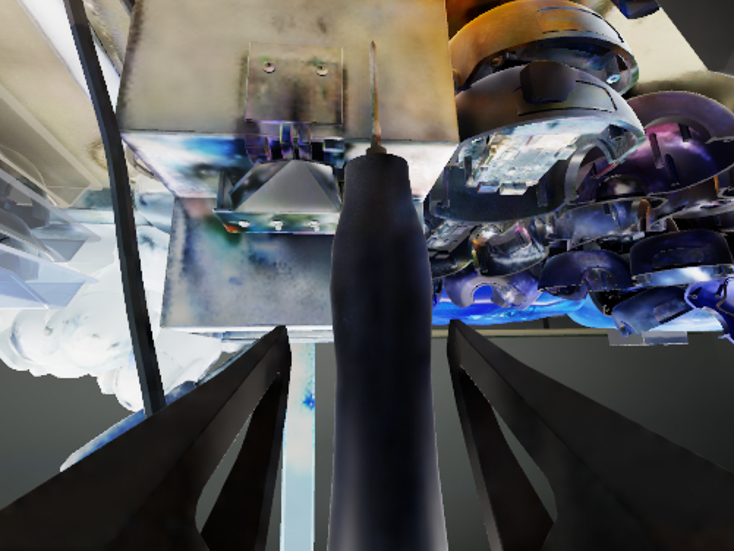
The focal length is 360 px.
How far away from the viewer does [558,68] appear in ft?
0.435

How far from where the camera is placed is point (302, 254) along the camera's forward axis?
0.562 feet

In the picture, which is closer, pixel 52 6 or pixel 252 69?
pixel 252 69

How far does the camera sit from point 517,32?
137mm

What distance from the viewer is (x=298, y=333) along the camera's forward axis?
258 millimetres

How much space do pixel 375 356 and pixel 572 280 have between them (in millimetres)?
378

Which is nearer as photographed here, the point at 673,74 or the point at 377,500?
the point at 377,500

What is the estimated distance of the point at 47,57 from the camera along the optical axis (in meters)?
0.183

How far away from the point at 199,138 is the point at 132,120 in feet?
0.073

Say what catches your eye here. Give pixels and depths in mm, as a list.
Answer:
- black cable (110, 138): 102 mm

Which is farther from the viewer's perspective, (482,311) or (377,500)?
(482,311)

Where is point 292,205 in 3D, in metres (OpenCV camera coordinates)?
(-0.030, -0.029, 0.144)

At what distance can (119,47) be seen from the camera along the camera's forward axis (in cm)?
17.8

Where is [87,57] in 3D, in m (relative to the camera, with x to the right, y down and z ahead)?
(-0.082, -0.064, 0.101)

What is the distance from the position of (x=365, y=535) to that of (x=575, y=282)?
392 millimetres

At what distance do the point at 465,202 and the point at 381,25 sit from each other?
0.115 metres

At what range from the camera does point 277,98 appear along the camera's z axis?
0.128 meters

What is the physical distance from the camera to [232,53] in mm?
132
